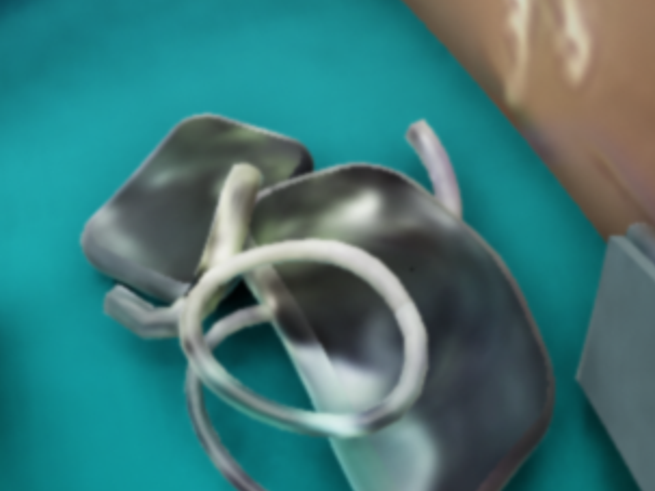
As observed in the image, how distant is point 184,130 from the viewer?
9.9 centimetres

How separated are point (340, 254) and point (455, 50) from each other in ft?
0.211

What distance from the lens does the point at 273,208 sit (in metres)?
0.086

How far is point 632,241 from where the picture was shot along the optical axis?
0.247 ft

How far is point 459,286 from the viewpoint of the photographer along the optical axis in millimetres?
82

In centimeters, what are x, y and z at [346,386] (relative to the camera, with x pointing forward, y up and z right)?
(6.9, -1.5, 0.2)

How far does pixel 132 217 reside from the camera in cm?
8.9

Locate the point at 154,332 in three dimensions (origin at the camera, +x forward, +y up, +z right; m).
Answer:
(0.077, -0.010, -0.020)

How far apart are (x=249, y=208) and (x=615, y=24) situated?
0.162 ft

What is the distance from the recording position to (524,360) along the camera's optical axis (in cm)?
7.6

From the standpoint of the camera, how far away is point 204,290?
70 millimetres

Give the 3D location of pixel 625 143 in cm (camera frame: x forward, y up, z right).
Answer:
(8.3, 1.3, 4.0)

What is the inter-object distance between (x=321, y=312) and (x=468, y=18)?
0.198 ft

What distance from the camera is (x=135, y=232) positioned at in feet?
0.289

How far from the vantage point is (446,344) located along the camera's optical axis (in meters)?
0.075
